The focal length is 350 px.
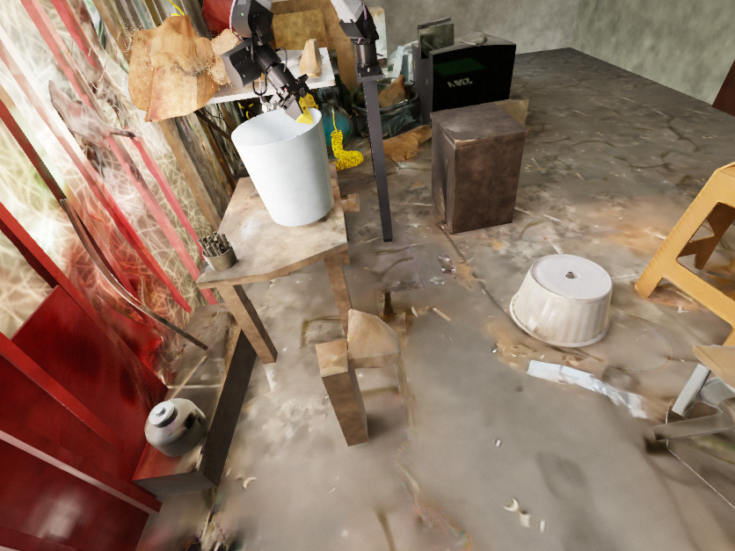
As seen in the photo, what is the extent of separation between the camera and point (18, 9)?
30.39 inches

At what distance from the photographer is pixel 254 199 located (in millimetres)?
1120

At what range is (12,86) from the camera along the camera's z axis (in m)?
0.707

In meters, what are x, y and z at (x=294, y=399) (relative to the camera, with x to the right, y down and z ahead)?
(-0.206, 0.353, 1.023)

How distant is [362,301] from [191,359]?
0.568 meters

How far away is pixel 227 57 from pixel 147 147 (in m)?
0.432

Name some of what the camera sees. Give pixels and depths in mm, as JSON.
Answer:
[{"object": "yellow coiled air hose", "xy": [335, 139], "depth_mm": 2048}, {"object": "tall white canister", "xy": [293, 197], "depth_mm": 898}, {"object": "cream upturned ribbed plant pot", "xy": [573, 308], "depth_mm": 956}, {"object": "dark brown rectangular block", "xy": [460, 180], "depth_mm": 1379}]

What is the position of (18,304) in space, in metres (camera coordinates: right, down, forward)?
(-0.585, 0.049, 0.631)

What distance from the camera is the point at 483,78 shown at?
2124 millimetres

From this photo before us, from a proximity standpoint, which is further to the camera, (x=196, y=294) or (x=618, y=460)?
(x=196, y=294)

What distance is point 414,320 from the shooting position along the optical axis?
1192mm

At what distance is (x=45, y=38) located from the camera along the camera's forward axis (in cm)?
78.3

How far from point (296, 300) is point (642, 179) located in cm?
173.1

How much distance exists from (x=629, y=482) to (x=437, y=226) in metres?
1.121

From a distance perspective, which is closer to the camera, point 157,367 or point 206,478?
point 206,478

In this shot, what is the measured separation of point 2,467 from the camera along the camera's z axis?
1.851ft

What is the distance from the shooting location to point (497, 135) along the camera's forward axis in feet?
4.219

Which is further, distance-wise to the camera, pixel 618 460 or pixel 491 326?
pixel 491 326
